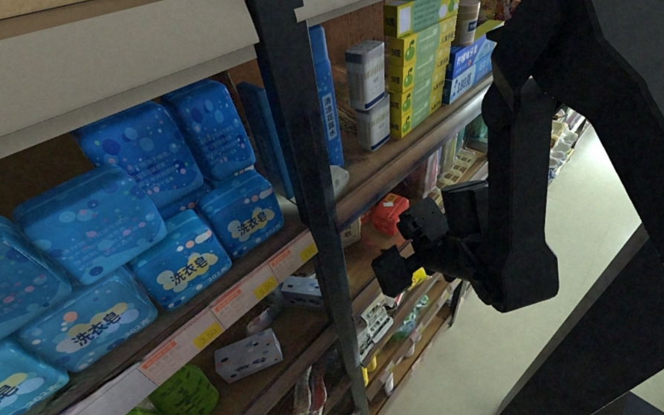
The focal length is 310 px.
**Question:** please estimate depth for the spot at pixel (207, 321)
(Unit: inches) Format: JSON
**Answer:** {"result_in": 14.2}

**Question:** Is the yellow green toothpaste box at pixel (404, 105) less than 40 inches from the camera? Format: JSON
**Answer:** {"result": true}

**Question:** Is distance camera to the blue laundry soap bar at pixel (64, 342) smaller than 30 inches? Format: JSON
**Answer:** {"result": true}

